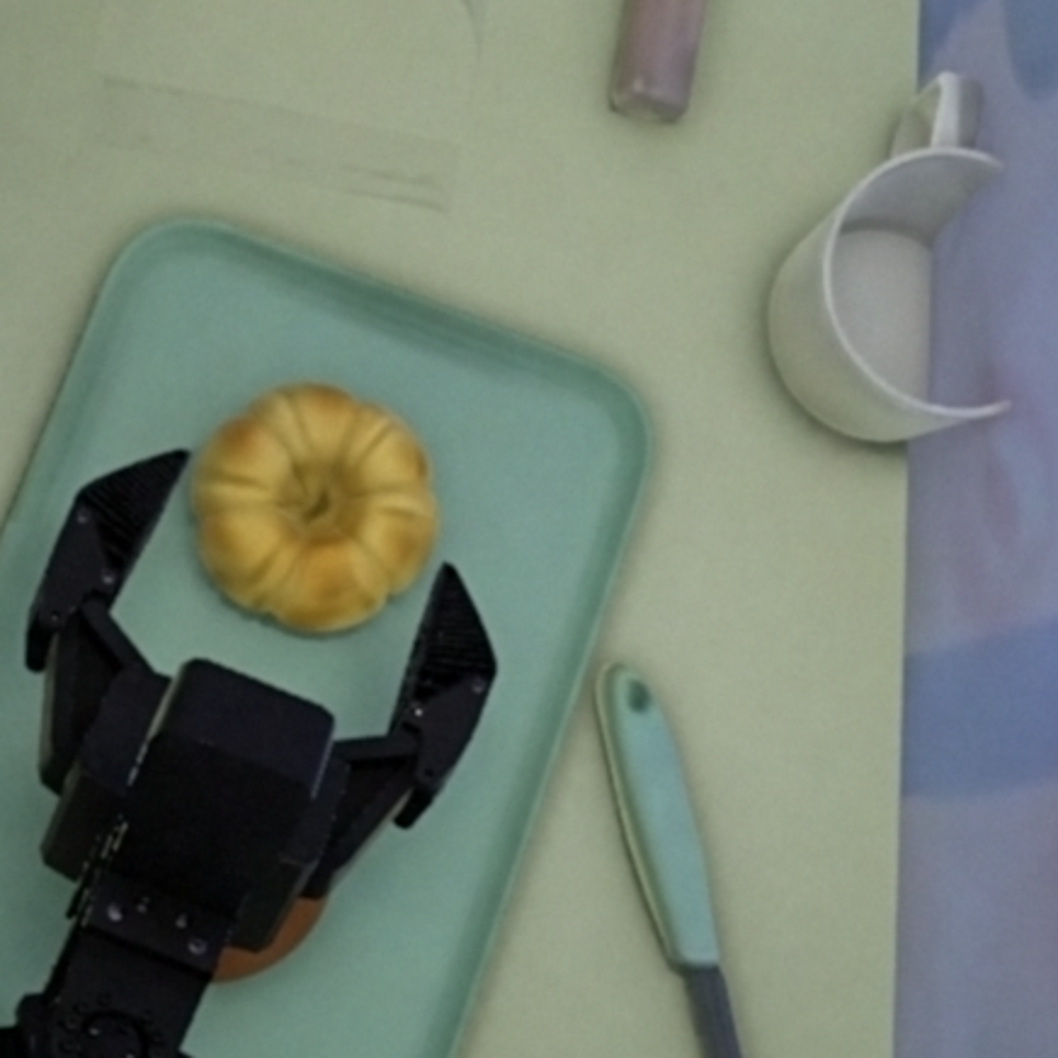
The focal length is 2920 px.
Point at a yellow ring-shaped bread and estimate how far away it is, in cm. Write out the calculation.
Location: (294, 532)
Edges: (199, 457), (429, 555)
Apparent size = √((429 - 199)² + (555 - 457)²) = 250 px
True size ≈ 9.1 cm
Distance = focal length × true size / apparent size = 2920 × 9.1 / 250 = 106.3 cm
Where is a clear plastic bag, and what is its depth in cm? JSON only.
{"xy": [270, 1], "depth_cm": 114.3}
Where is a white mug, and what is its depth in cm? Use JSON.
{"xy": [831, 336], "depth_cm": 105.1}
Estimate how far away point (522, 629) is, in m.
1.10
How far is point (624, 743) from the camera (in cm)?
108.9
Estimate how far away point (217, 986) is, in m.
1.06
